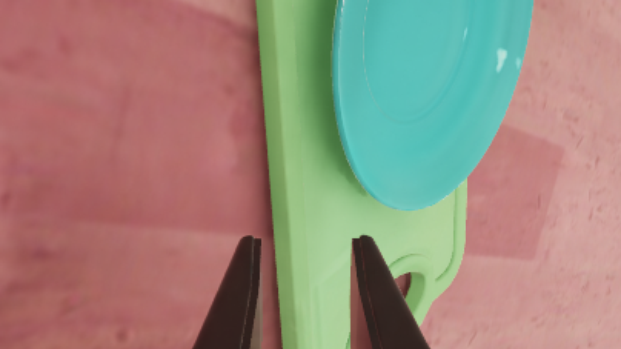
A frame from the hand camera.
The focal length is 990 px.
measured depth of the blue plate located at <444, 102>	28.0 cm
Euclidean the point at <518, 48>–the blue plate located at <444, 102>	3.3 cm
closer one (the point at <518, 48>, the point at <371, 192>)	the point at <371, 192>
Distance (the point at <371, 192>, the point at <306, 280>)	2.8 cm
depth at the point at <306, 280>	25.0 cm
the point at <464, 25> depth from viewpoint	28.1 cm
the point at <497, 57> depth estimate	29.3 cm
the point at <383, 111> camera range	25.6 cm
